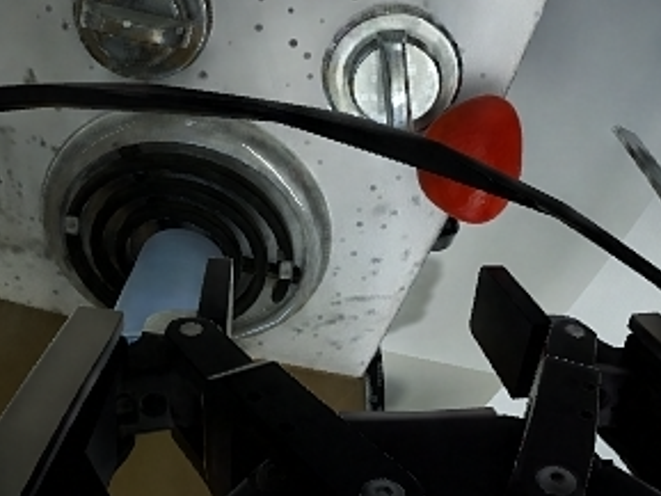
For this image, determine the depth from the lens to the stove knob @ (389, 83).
7.8 inches
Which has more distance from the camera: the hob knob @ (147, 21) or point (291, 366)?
point (291, 366)
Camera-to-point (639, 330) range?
4.8 inches
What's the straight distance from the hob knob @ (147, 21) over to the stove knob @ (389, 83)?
3.4 inches
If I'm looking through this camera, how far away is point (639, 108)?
33.2 inches
